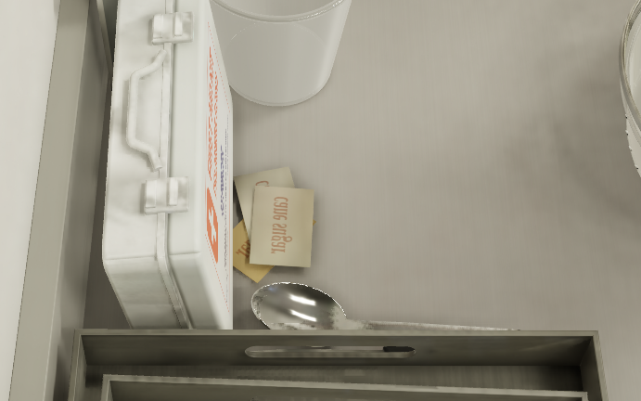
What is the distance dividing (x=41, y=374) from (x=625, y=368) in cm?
35.9

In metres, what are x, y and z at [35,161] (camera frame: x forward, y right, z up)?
(0.766, -0.164, 0.022)

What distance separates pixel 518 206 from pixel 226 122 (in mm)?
202

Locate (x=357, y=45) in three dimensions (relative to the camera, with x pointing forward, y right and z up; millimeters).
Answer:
(961, 27, 112)

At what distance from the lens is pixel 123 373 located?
2.489ft

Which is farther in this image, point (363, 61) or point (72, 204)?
point (363, 61)

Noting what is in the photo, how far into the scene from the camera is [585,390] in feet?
2.48

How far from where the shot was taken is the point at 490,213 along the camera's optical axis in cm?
88.5

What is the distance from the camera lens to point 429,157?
90.8 centimetres

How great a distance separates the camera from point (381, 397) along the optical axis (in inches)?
28.61

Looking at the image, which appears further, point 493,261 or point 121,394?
point 493,261

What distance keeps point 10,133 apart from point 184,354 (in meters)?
0.16

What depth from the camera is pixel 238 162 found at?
2.955ft

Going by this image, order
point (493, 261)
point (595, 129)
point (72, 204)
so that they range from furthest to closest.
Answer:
point (595, 129)
point (493, 261)
point (72, 204)

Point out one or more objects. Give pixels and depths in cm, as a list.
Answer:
- sugar packet [278, 210]: 87.0 cm

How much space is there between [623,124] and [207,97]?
314 mm

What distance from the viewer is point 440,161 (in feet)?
2.98

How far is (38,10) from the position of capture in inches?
30.35
